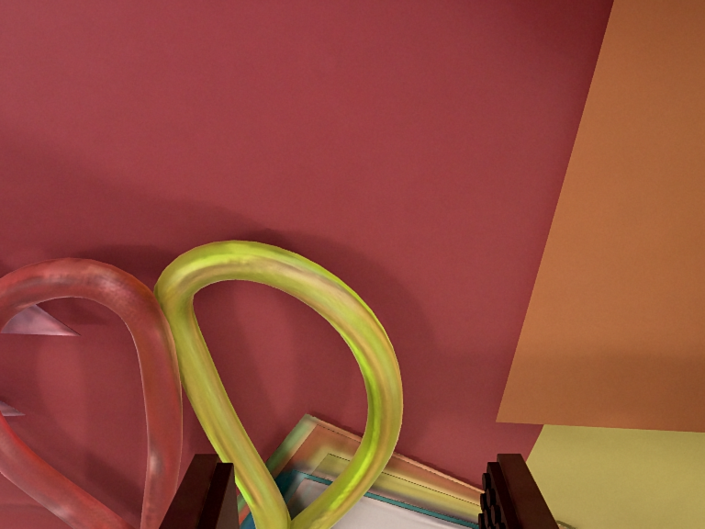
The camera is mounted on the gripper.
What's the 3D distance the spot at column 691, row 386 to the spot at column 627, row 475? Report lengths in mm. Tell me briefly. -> It's about 37 millimeters.
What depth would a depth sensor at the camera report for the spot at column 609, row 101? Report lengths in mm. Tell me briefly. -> 124 millimeters or so.
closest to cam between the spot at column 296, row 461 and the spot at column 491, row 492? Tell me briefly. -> It's the spot at column 491, row 492.
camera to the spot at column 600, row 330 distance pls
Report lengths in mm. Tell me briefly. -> Estimated at 154 millimeters.
